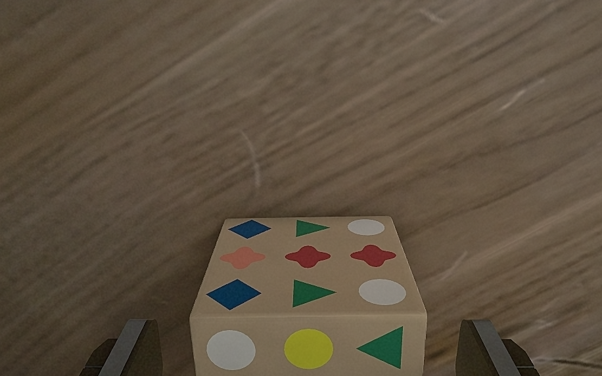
Can you see whether the point at (564, 244) or the point at (271, 42) is farther from the camera?
Answer: The point at (564, 244) lies farther out.
Work out how far the point at (574, 201) is from the camera's viewpoint.
Answer: Depth: 16.8 centimeters.
How far into the scene is the point at (11, 188), counting from the camera?
Answer: Maybe 16.8 centimeters.
The point at (31, 163) is how far from the camera?
Answer: I'd say 16.5 centimeters.
How far off is the point at (141, 67) from whoever took this picture?
Answer: Estimated at 15.3 centimeters.
